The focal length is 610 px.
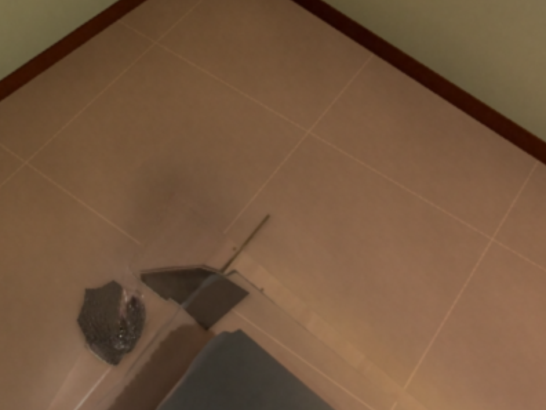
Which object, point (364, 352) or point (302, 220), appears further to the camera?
point (302, 220)

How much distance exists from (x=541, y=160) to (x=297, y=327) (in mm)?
1213

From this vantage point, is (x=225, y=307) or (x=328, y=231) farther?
(x=328, y=231)

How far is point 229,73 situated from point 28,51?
0.83 metres

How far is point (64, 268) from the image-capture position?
6.868 ft

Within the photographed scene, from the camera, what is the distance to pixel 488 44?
2.35 meters

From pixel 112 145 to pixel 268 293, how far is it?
2.799ft

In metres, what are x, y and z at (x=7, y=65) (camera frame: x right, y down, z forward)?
(-1.056, -0.555, 2.346)

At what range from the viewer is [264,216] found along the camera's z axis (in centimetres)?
228.3

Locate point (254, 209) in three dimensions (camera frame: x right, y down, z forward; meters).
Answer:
(-0.073, 0.016, 2.293)

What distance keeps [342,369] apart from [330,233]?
1.625 feet

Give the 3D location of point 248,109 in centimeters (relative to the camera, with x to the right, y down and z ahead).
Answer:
(-10.3, -39.0, 252.3)

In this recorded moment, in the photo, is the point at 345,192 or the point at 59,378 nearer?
the point at 59,378

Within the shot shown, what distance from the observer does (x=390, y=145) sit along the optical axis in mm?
2502

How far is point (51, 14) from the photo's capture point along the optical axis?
2.37m

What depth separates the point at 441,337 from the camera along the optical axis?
2123 mm

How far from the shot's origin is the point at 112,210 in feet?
7.31

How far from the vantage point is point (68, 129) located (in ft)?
7.83

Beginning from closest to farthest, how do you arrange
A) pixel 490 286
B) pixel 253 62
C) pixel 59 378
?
pixel 59 378 → pixel 490 286 → pixel 253 62

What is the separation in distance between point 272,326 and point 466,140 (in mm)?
1128

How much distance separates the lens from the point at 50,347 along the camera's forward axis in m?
1.95

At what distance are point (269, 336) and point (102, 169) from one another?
90.2 centimetres

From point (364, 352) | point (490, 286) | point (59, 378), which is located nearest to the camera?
point (59, 378)
